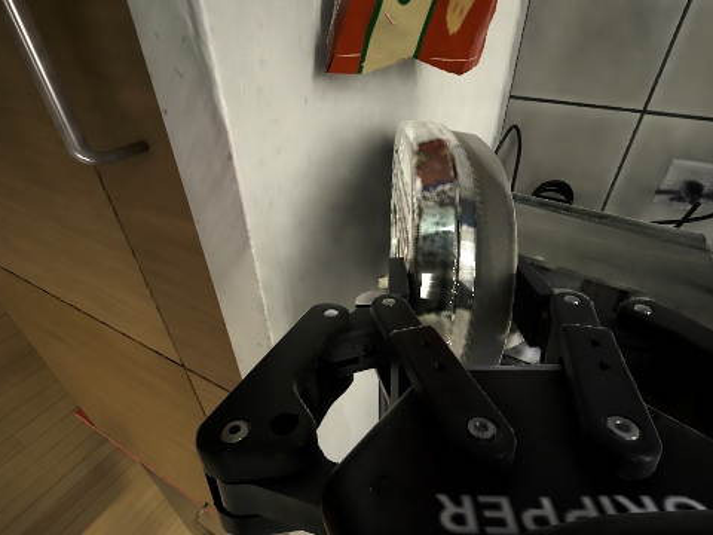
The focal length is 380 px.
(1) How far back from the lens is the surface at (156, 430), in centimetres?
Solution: 66.0 centimetres.
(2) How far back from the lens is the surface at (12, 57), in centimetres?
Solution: 26.5 centimetres.
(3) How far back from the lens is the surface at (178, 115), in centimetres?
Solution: 15.4 centimetres.
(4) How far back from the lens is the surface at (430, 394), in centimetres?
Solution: 7.8 centimetres.
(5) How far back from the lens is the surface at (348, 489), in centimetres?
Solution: 6.7 centimetres.
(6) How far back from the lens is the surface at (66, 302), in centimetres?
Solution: 52.0 centimetres.
